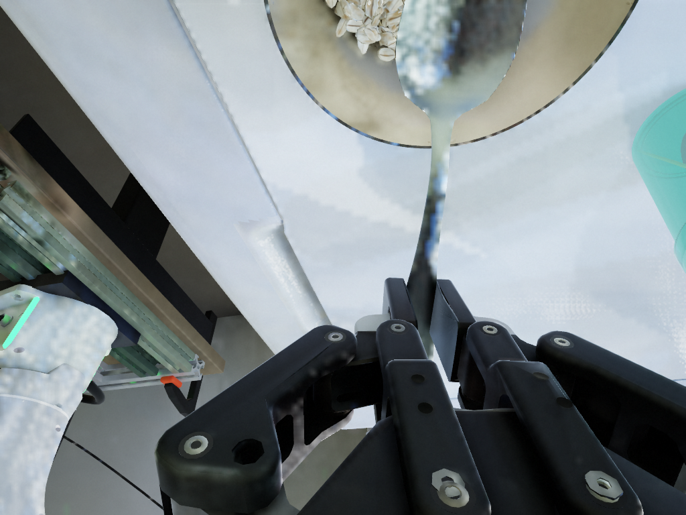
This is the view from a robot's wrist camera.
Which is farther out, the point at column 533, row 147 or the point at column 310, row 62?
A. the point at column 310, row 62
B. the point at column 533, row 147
B. the point at column 533, row 147
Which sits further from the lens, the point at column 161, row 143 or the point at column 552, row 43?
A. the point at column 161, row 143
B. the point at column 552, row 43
A. the point at column 161, row 143
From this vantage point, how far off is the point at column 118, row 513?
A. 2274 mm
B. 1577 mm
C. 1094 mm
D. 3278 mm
B. 1577 mm
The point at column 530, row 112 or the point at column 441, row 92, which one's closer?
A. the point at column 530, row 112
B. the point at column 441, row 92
B. the point at column 441, row 92
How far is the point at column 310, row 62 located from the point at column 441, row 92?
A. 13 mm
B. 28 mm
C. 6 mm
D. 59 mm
D. 59 mm
